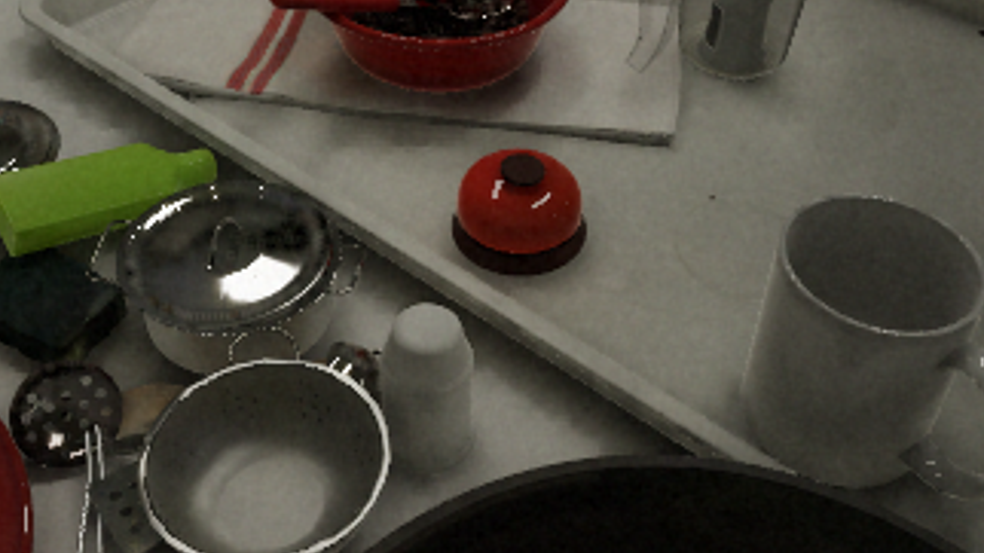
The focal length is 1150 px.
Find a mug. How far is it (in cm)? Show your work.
Location: (866, 294)
Edge pixels: (877, 485), (907, 204)
Apparent size = √((907 - 877)² + (485 - 204)²) = 283 px
Physical size ≈ 11.8 cm
Depth = focal length × physical size / apparent size = 1150 × 11.8 / 283 = 48.0 cm
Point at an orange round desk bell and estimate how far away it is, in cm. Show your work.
Location: (539, 221)
Edge pixels: (452, 213), (583, 213)
Apparent size = 583 - 452 = 131 px
Physical size ≈ 6.6 cm
Depth = focal length × physical size / apparent size = 1150 × 6.6 / 131 = 57.9 cm
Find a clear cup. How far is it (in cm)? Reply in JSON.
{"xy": [768, 7], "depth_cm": 66.8}
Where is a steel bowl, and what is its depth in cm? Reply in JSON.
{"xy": [261, 511], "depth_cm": 46.3}
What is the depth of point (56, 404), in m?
0.496
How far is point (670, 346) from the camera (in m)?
0.541
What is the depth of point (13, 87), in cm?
69.9
